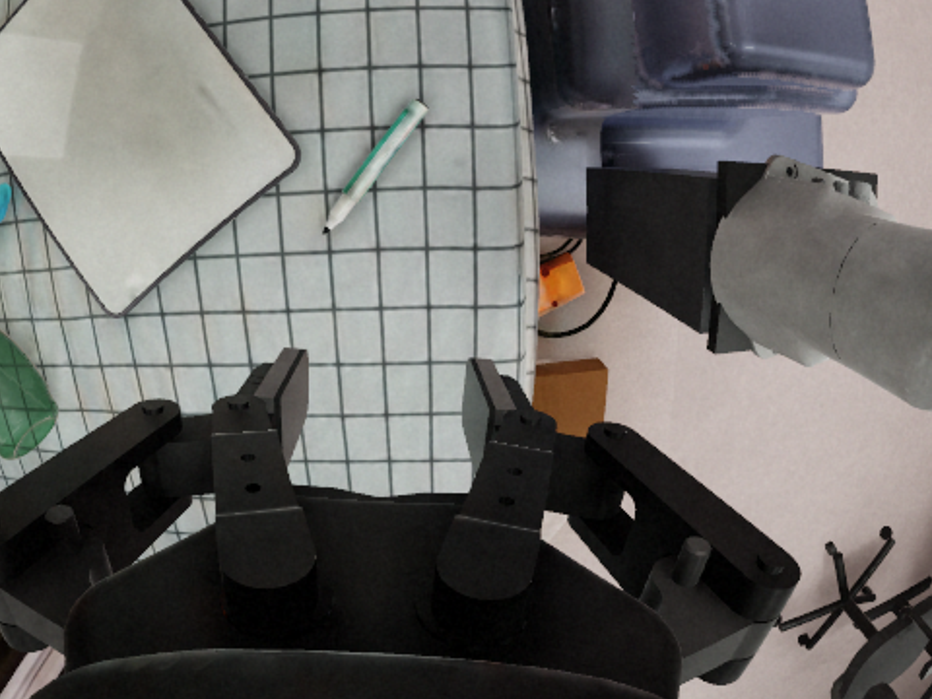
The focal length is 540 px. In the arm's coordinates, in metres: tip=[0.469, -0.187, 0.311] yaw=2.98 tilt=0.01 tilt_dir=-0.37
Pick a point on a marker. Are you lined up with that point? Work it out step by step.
Marker: pixel (373, 171)
Where the gripper would land: (397, 245)
Offset right in the image ≈ -0.020 m
Offset up in the image ≈ 0.056 m
Image right, in the arm's axes = (cos(yaw), sin(yaw)) = (cos(2.98), sin(2.98)) = (-0.987, 0.161)
Image up, in the arm's axes = (-sin(yaw), cos(yaw)) = (-0.161, -0.987)
Move = offset right × image right + offset up × image up = -0.020 × (-0.987, 0.161) + 0.056 × (-0.161, -0.987) = (0.011, -0.058) m
New position = tip + move = (0.469, -0.187) + (0.011, -0.058) = (0.480, -0.245) m
Length of the move = √(0.011² + (-0.058)²) = 0.059 m
Lined up (within 0.02 m)? 0.059 ≥ 0.02, so no
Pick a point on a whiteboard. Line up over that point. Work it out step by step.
Whiteboard: pixel (113, 63)
Where the gripper would land: (397, 245)
Offset right in the image ≈ -0.242 m
Offset up in the image ≈ 0.147 m
Image right, in the arm's axes = (cos(yaw), sin(yaw)) = (cos(2.98), sin(2.98)) = (-0.987, 0.161)
Image up, in the arm's axes = (-sin(yaw), cos(yaw)) = (-0.161, -0.987)
Move = offset right × image right + offset up × image up = -0.242 × (-0.987, 0.161) + 0.147 × (-0.161, -0.987) = (0.215, -0.184) m
New position = tip + move = (0.469, -0.187) + (0.215, -0.184) = (0.684, -0.371) m
Length of the move = √(0.215² + (-0.184)²) = 0.283 m
Lined up before moving (within 0.02 m)? 0.283 ≥ 0.02, so no
